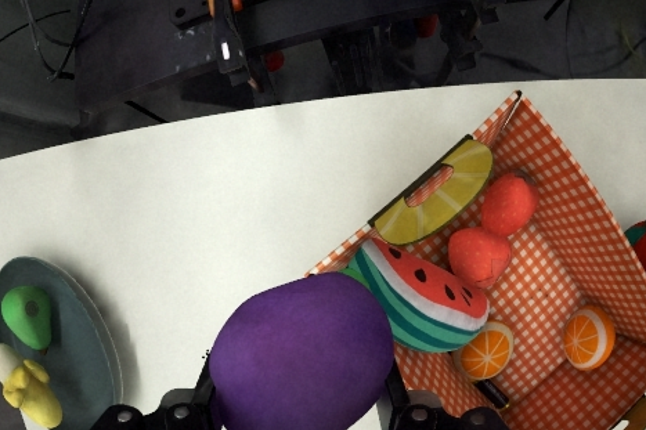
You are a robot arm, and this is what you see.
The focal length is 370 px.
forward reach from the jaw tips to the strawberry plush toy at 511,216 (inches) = 3.7
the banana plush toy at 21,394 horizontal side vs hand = left
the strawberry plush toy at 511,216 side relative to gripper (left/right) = right
